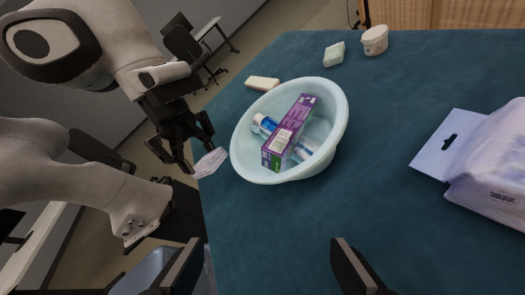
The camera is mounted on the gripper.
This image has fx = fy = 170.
Would the light purple tissue pack near (508,181) remain out ahead of the end effector after it moves 3 inches forward? (Y/N)
N

What planar move lines the claw up with the light purple tissue pack near (508,181), no forward motion? (in inches)
8.6 inches right; 1.3 inches up

What would it take, sideways and vertically, for the arm to point at point (379,79)? (in inches)
10.0 inches right; 7.3 inches up

If the hand keeps moving straight where it points, how far until the fingertips are level with point (69,65)? (in inches)
5.2 inches

Is point (69,65) higher or lower than the gripper's aim point in the wrist camera, and by what distance? (in inches)
6.6 inches up

